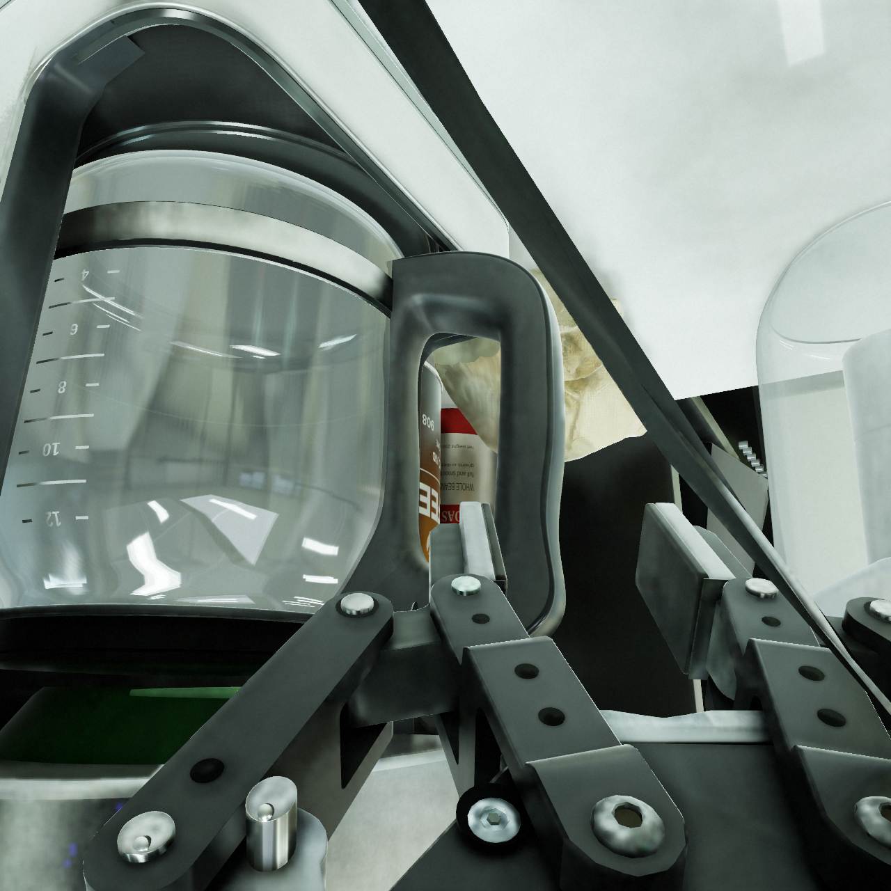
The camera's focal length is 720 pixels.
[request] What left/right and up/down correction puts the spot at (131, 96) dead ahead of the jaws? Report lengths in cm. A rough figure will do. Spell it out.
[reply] Left by twelve centimetres and up by ten centimetres
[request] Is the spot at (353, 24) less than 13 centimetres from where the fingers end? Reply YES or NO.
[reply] NO
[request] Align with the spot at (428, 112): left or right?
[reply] Left
